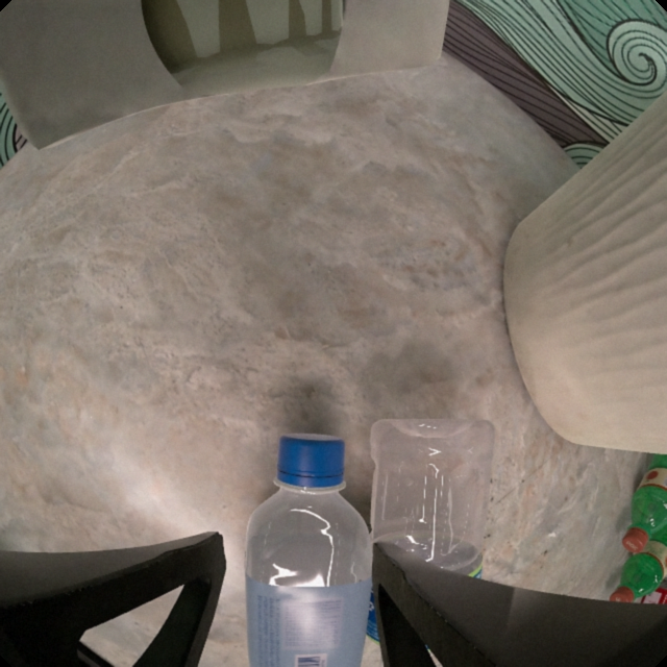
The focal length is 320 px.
closest to end effector among the clear plastic bottle at <283, 546> and the spot at <20, 395>: The clear plastic bottle at <283, 546>
remaining stroke from the gripper tips to the spot at <306, 367>: 10 centimeters
gap fingertips the spot at <602, 355>: 17 centimeters
